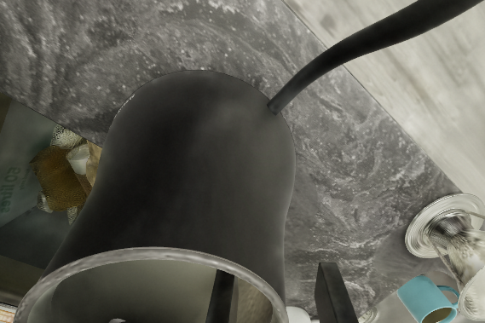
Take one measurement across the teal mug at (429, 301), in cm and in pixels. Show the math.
True size ≈ 10.9 cm
Opposite edges: (411, 315), (449, 286)
Size in the image = √((449 − 411)² + (315 − 286)²) = 48 px
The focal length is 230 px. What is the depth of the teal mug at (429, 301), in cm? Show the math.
Depth = focal length × true size / size in the image = 230 × 10.9 / 48 = 52.2 cm
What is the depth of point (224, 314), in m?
0.071
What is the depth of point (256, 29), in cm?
17.1
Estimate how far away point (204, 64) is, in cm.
17.7
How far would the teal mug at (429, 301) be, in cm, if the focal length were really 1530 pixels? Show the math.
Depth = focal length × true size / size in the image = 1530 × 10.9 / 48 = 347.4 cm
